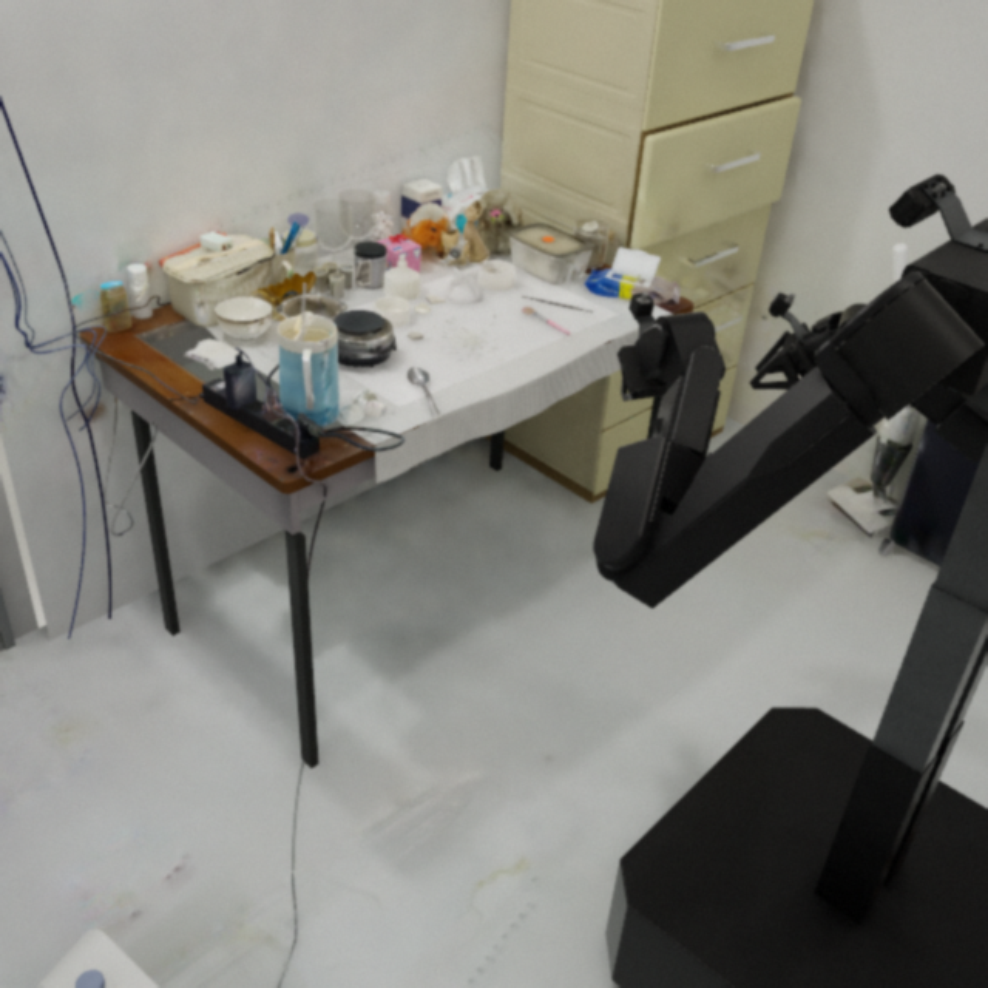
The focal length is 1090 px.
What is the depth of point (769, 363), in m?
1.708
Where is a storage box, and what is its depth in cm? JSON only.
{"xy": [551, 241], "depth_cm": 248.5}
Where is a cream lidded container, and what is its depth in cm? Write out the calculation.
Position in the image: (192, 292)
Edges: (171, 299), (271, 262)
Apparent size = sqrt((271 - 171)^2 + (299 - 262)^2) = 107 px
Real size: about 21.7 cm
Depth = focal length * real size / apparent size = 1090 * 21.7 / 107 = 221.1 cm
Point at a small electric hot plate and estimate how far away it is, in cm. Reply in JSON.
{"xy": [371, 343], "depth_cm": 207.1}
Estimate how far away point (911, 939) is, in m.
1.699
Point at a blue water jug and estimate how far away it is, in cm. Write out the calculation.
Position in the image: (315, 395)
Edges: (279, 370), (337, 368)
Apparent size = sqrt((337 - 279)^2 + (370 - 368)^2) = 58 px
Real size: about 9.9 cm
Depth = focal length * real size / apparent size = 1090 * 9.9 / 58 = 186.1 cm
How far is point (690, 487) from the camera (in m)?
1.235
